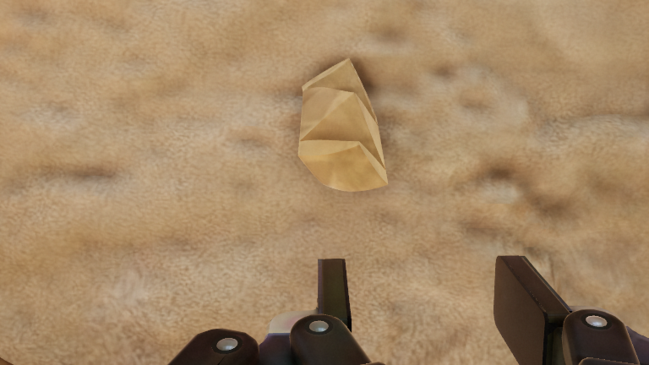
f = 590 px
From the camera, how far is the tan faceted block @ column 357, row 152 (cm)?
Around 19.3 cm.
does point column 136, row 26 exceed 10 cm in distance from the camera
Yes.
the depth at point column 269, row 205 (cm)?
The depth is 25.2 cm.
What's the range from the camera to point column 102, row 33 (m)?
I'd estimate 0.252 m.
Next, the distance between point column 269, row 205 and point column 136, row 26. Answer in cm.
About 9.5 cm, straight-line.
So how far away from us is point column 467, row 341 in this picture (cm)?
25.5 cm, roughly.
